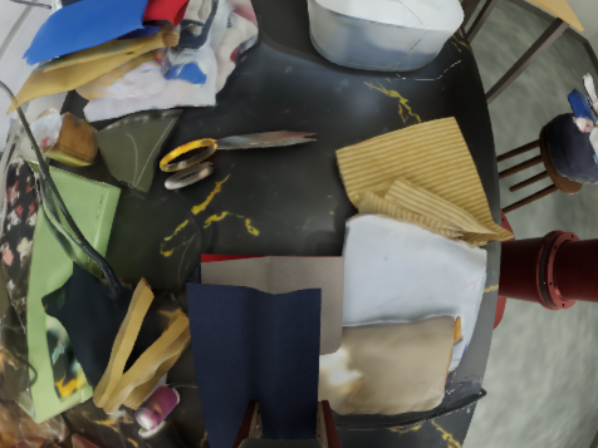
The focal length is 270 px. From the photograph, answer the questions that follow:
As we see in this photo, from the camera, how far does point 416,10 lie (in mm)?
202

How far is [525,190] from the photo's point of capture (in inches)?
40.68

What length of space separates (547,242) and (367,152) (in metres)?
0.375

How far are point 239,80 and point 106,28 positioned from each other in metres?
0.173

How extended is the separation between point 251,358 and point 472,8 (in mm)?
922

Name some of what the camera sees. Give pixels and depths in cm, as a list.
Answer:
- small pink cylinder [161,408]: 21.4 cm

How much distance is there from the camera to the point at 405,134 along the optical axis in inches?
10.81

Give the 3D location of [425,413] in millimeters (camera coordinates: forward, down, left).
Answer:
(239, 218, -147)

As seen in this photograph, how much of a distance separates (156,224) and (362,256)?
223 millimetres

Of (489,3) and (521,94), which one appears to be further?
(521,94)

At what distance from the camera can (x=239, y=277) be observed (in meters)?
0.218

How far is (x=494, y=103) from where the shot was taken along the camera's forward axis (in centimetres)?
109.6

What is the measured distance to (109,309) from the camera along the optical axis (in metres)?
0.247

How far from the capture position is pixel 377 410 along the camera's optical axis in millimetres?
233

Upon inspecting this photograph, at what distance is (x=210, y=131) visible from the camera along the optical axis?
11.42 inches

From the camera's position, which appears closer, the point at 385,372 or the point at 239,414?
the point at 239,414

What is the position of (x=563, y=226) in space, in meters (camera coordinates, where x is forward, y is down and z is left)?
(0.996, 0.008, -1.448)

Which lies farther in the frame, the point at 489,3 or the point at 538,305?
the point at 538,305
